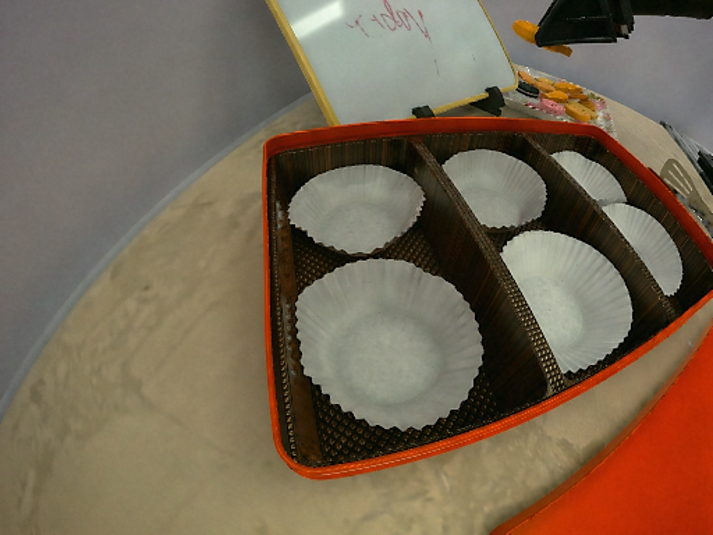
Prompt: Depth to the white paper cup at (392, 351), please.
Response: 159 mm

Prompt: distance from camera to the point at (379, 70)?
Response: 260 mm

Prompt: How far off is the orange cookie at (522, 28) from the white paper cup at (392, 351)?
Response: 312 mm

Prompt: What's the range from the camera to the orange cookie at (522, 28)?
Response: 208 mm

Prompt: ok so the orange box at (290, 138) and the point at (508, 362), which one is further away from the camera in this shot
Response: The orange box at (290, 138)

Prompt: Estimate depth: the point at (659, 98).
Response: 444 mm

